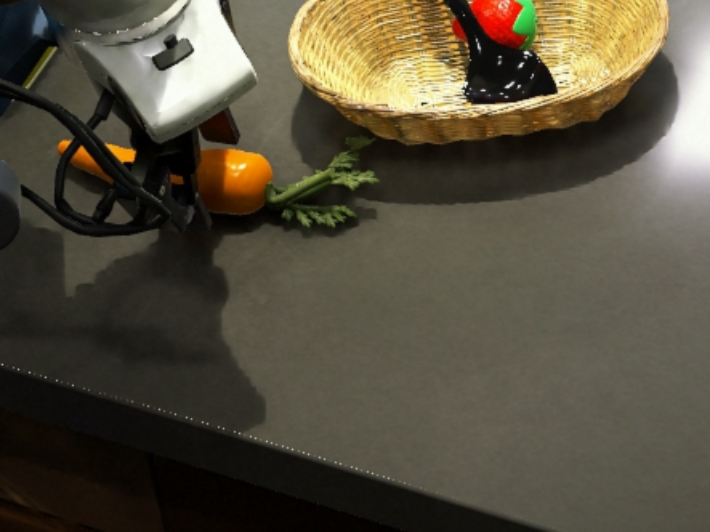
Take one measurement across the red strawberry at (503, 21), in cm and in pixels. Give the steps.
Physical size ≈ 3.5 cm
Edges: (486, 33), (532, 2)
Apparent size = √((532 − 486)² + (33 − 2)²) = 55 px
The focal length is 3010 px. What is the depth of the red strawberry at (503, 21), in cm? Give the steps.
Distance from the camera = focal length × physical size ÷ apparent size = 3010 × 3.5 ÷ 55 = 191.5 cm
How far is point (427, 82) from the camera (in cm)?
182.3
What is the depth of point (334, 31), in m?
1.821
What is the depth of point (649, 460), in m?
1.606
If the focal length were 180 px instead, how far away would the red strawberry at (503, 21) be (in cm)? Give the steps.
Distance from the camera = focal length × physical size ÷ apparent size = 180 × 3.5 ÷ 55 = 11.5 cm
